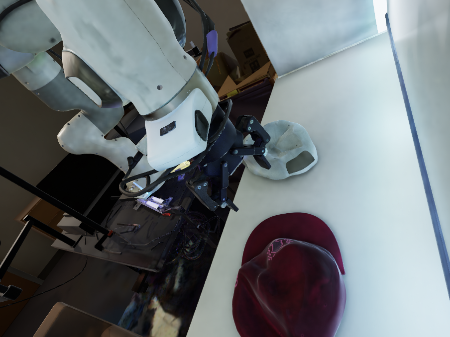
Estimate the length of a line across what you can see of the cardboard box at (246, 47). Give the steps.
Real size ≈ 25.6 cm
Endpoints: (237, 28), (257, 68)
Apparent size = √((257 − 237)² + (68 − 28)²) = 45 px
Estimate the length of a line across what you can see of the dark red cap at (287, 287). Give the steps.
Real size ≈ 18.4 cm
Endpoints: (234, 287), (345, 287)
Apparent size = 345 − 234 = 111 px
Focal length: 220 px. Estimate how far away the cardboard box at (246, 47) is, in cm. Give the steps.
Depth = focal length × real size ÷ apparent size = 220 × 25.6 ÷ 45 = 125.2 cm
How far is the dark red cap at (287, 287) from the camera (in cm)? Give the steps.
Depth = focal length × real size ÷ apparent size = 220 × 18.4 ÷ 111 = 36.5 cm
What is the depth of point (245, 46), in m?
1.297
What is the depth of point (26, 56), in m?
0.484
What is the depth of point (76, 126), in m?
0.716
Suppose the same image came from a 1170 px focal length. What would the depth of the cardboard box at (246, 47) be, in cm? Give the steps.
Depth = focal length × real size ÷ apparent size = 1170 × 25.6 ÷ 45 = 665.6 cm
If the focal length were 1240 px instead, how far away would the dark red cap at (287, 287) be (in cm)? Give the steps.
Depth = focal length × real size ÷ apparent size = 1240 × 18.4 ÷ 111 = 205.5 cm
